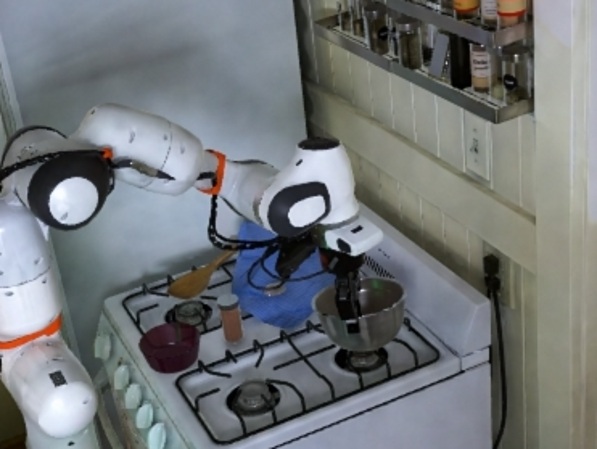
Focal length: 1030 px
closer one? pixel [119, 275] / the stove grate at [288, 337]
stove grate at [288, 337]
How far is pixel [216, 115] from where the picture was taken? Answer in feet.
7.4
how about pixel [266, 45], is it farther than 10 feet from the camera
no
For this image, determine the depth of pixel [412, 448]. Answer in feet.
6.3
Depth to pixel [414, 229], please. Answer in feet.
7.2
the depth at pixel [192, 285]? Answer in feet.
7.1
